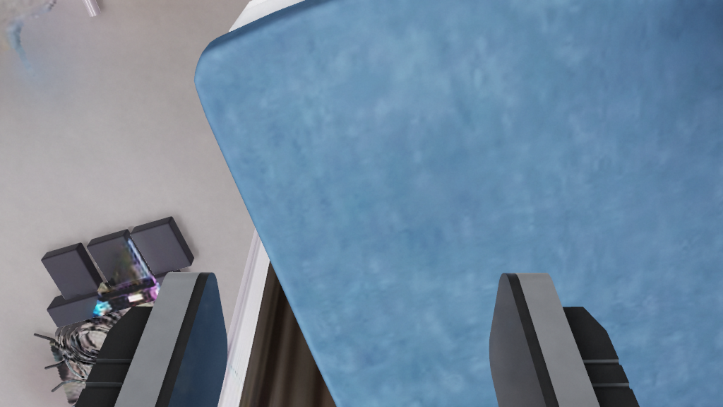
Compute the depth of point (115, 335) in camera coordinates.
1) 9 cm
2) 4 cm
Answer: 1)
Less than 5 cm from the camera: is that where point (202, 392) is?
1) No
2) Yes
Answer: 1)
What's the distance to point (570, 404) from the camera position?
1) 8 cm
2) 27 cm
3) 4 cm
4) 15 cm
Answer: 1)
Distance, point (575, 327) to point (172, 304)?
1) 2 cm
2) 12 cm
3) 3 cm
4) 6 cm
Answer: 4)
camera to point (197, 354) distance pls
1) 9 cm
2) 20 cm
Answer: 1)
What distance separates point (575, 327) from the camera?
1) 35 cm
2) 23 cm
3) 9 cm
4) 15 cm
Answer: 3)
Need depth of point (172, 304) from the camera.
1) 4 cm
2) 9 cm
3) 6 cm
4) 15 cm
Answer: 2)
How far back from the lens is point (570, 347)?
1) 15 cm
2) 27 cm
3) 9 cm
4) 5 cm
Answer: 3)
